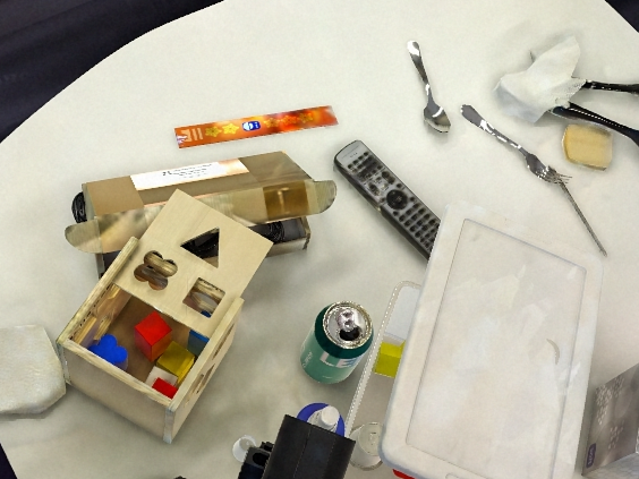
Q: The white cloth located at (35, 375) and the pale yellow block located at (580, 140): which is further from the camera?
A: the pale yellow block
Q: How far from the white cloth located at (35, 375) is the pale yellow block located at (580, 140) in mm?
A: 797 mm
Q: How far away from the viewer does the white container lid located at (465, 391) sit in mm?
A: 928 mm
Q: Next, the distance between the wooden shape sorter located at (146, 298) and the remote located at (373, 181). Use mm.
A: 372 mm
